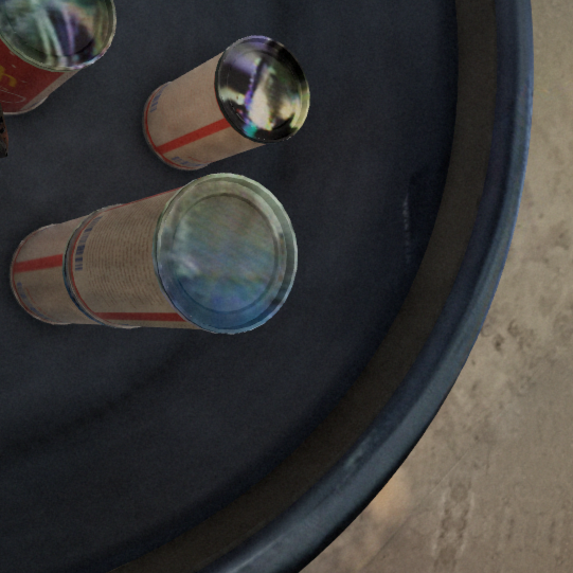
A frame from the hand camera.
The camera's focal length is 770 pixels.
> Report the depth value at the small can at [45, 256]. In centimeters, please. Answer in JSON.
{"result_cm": 33.1}
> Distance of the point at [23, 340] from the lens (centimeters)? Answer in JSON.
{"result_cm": 38.0}
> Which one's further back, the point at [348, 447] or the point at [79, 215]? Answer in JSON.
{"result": "point at [79, 215]"}
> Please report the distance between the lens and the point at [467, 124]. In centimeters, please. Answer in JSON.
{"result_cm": 37.6}
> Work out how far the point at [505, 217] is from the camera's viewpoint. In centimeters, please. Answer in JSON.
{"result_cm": 35.9}
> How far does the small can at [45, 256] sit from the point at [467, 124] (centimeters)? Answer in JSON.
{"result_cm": 21.0}
